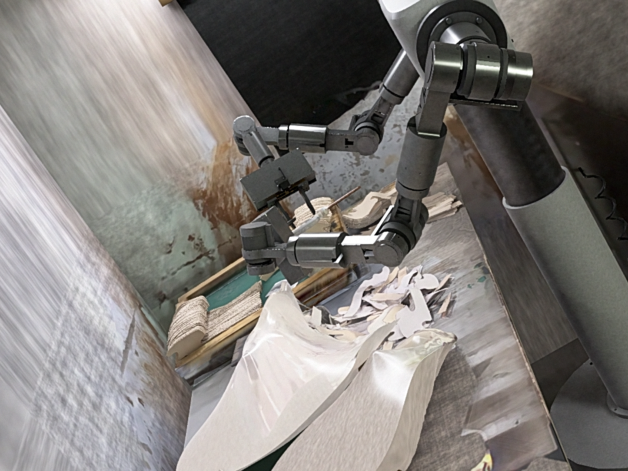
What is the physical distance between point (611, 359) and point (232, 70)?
128.0cm

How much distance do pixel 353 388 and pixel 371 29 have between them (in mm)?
1320

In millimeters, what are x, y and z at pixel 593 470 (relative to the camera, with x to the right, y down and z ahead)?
(634, 533, 2596)

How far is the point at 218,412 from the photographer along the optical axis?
2.31 m

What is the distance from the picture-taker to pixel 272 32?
10.199ft

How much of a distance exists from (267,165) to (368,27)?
562 millimetres

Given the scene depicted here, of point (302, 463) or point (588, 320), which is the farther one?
point (588, 320)

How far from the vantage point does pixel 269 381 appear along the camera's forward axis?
228.1 centimetres

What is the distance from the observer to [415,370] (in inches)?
80.36

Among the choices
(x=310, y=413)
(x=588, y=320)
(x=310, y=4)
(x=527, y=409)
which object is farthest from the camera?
(x=310, y=4)

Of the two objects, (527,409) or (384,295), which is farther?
(384,295)

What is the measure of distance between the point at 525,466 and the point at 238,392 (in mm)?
656

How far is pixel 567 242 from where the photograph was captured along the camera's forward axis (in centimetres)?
247.1

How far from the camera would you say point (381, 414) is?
6.524 ft

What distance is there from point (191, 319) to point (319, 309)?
43.3cm

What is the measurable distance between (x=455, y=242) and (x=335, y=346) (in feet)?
1.51

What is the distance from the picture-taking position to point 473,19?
2.16 metres

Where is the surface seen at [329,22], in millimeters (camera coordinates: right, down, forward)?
(43, -575, 3109)

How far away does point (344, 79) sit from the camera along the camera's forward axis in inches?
124.69

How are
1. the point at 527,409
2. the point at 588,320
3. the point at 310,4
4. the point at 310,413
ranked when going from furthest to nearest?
the point at 310,4 → the point at 588,320 → the point at 310,413 → the point at 527,409

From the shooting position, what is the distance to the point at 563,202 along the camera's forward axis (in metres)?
2.44

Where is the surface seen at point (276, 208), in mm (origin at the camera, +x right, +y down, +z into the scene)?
(-84, -60, 2572)

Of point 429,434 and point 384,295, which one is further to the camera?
point 384,295
